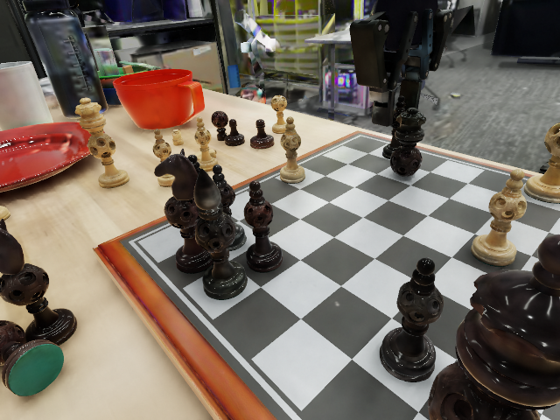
how far away is the red cup seen at (154, 91) from the dark water bottle seen at (71, 46)
In metres, please.
0.233 meters

Of the point at (120, 270) and the red cup seen at (154, 91), which one is farther from the camera?
the red cup seen at (154, 91)

So how far is the point at (370, 305) from the point at (281, 339) (metres)?
0.061 meters

